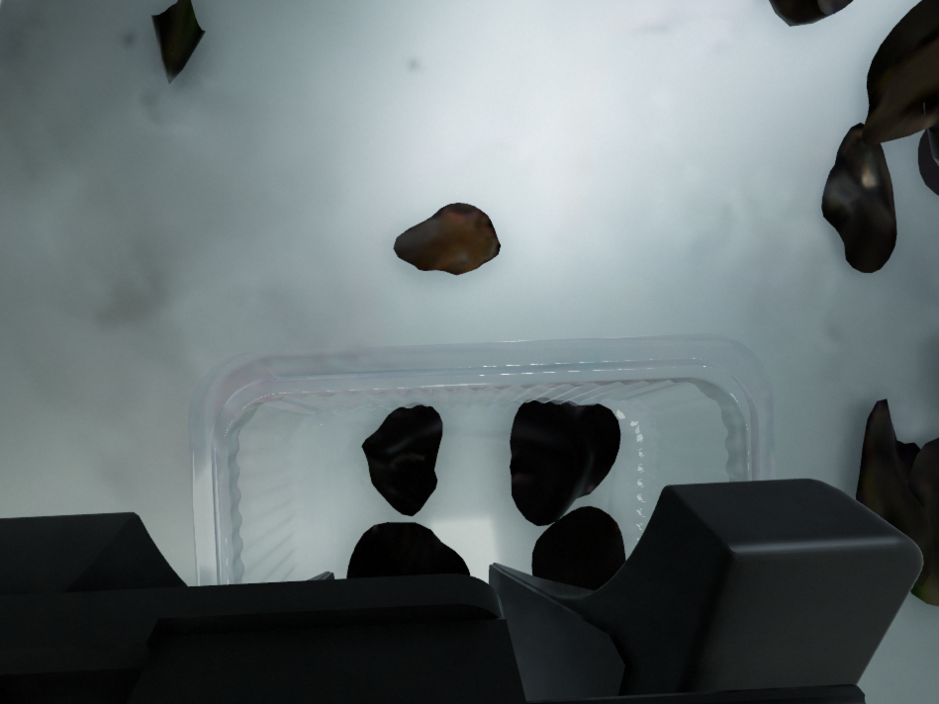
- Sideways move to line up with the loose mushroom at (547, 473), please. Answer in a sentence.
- The lateral offset of the loose mushroom at (547, 473) from the gripper fingertips is 4.8 centimeters to the right.
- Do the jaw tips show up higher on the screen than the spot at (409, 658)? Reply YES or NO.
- YES.
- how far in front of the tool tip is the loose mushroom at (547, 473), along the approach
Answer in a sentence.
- The forward offset of the loose mushroom at (547, 473) from the gripper's fingertips along the gripper's pointing direction is 1.7 centimeters.
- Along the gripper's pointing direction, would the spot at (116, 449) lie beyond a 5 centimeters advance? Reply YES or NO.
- NO
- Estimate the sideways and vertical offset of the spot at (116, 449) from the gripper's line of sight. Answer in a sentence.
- Along its own axes, the gripper should go toward the spot at (116, 449) by 11.2 centimeters to the left and 3.1 centimeters up.
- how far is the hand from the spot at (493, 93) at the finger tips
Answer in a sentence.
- The spot at (493, 93) lies roughly 18.0 centimeters from the fingertips.
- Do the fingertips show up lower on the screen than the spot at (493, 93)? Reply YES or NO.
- YES.
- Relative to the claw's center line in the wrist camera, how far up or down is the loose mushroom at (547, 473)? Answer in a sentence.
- In the eye-in-hand camera, the up/down gap between the gripper's aim and the loose mushroom at (547, 473) is 3.0 centimeters up.
